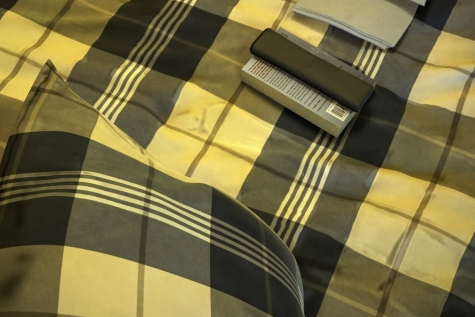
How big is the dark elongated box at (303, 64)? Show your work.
Physical size: about 18.8 cm
Edges: (256, 38), (366, 100)
Size in the image = sqrt((366 - 256)^2 + (100 - 38)^2) = 126 px
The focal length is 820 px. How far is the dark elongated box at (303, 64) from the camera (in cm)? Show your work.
Depth = focal length * physical size / size in the image = 820 * 18.8 / 126 = 122.3 cm
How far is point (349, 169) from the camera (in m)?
1.152
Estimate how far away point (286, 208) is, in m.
1.123
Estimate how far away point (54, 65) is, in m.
1.221
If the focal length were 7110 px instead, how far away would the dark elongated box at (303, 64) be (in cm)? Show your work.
Depth = focal length * physical size / size in the image = 7110 * 18.8 / 126 = 1060.9 cm
